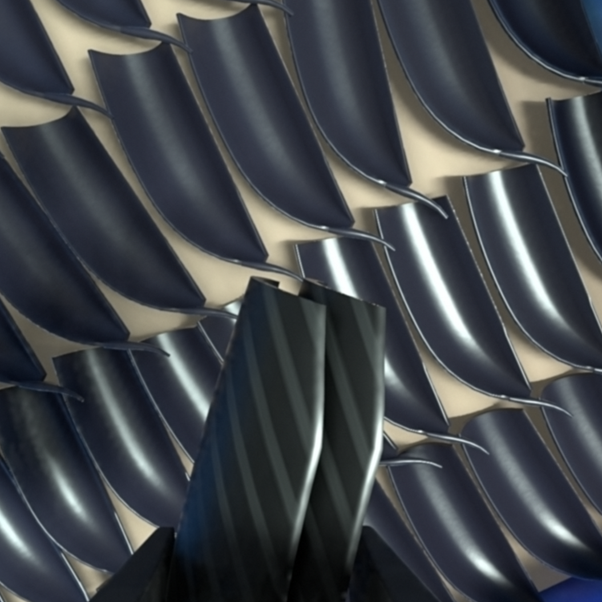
Going 11 inches along the direction the fingers point: short of the dark navy curved shell seen at (467, 343) still? (yes/no)
No
gripper has to go right for the dark navy curved shell seen at (467, 343)? (yes/no)
Yes
